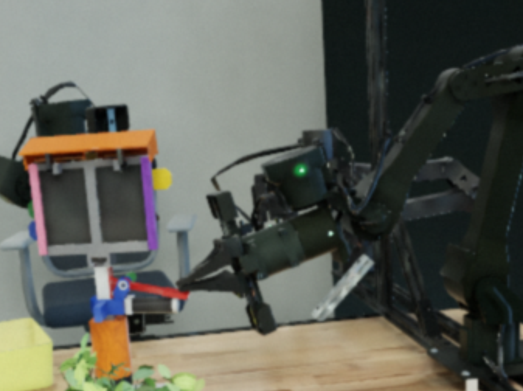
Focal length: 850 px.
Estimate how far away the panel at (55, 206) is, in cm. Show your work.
True size ≈ 6.3 cm
Edge pixels: (34, 209), (86, 203)
Apparent size = √((86 − 34)² + (209 − 203)²) = 52 px
Distance from the camera = focal length × true size / apparent size = 850 × 6.3 / 52 = 103.0 cm
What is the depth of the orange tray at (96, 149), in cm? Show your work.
True size ≈ 15.9 cm
Edge pixels: (18, 155), (156, 145)
Apparent size = √((156 − 18)² + (155 − 145)²) = 138 px
Distance from the camera = focal length × true size / apparent size = 850 × 15.9 / 138 = 97.9 cm
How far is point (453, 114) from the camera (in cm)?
100.4
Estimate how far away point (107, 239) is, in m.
1.01
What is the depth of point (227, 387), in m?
1.16
